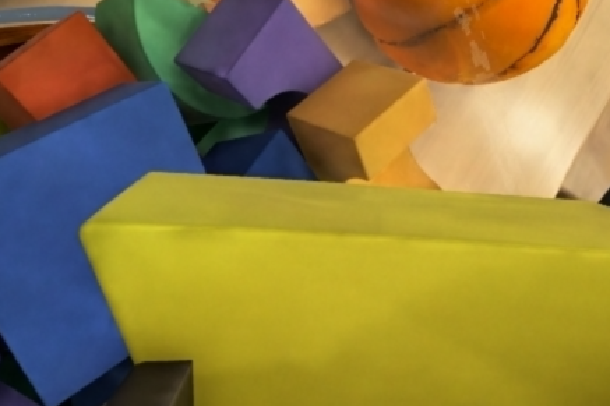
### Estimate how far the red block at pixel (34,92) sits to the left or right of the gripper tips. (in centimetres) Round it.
Left 11 cm

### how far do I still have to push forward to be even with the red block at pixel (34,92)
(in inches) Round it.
5 in

